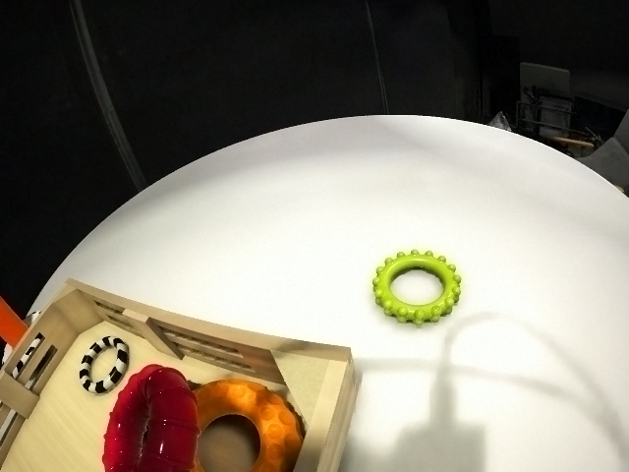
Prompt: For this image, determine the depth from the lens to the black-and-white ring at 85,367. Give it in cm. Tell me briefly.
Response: Depth: 18.0 cm.

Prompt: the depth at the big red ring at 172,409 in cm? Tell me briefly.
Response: Approximately 10.5 cm.

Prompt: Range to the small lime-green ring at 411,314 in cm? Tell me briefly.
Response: 17.8 cm or so.

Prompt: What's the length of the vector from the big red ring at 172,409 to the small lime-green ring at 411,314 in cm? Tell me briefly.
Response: Straight line: 15.3 cm.

